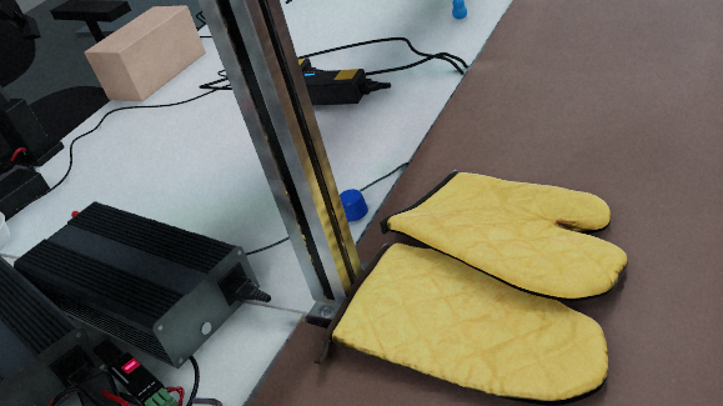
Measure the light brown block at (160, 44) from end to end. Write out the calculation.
True size: about 19.7 cm
Endpoints: (101, 84), (194, 23)
Apparent size = sqrt((194 - 101)^2 + (84 - 23)^2) = 111 px
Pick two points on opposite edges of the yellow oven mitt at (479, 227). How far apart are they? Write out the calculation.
True size: about 21.9 cm
Endpoints: (398, 211), (626, 257)
Apparent size = sqrt((626 - 398)^2 + (257 - 211)^2) = 233 px
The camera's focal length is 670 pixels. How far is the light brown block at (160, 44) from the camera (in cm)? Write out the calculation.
Distance from the camera = focal length * true size / apparent size = 670 * 19.7 / 111 = 118.9 cm
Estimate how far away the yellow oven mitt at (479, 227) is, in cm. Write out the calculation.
Distance from the camera = focal length * true size / apparent size = 670 * 21.9 / 233 = 63.0 cm
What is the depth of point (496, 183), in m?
0.69
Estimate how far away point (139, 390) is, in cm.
58.0
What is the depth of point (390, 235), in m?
0.69
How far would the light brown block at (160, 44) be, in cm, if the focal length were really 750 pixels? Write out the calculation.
Distance from the camera = focal length * true size / apparent size = 750 * 19.7 / 111 = 133.1 cm
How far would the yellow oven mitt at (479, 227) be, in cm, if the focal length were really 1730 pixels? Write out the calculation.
Distance from the camera = focal length * true size / apparent size = 1730 * 21.9 / 233 = 162.6 cm
